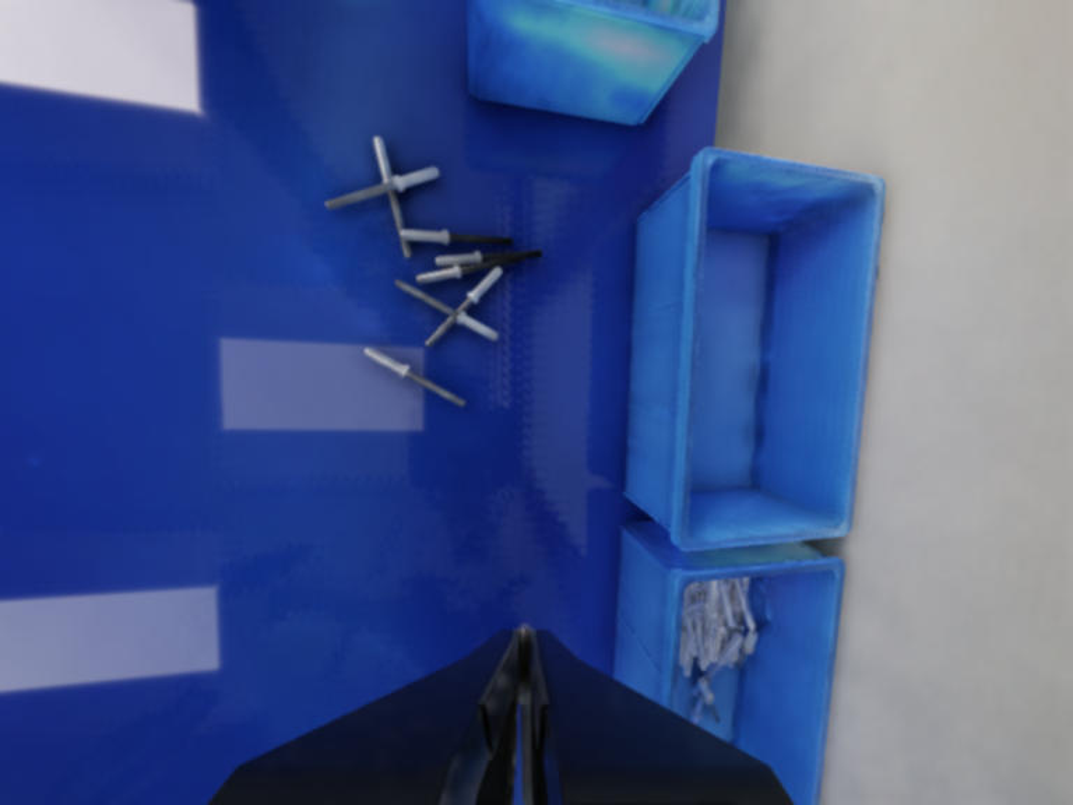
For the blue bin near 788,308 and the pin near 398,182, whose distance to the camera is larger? blue bin
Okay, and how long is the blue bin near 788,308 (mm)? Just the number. 146
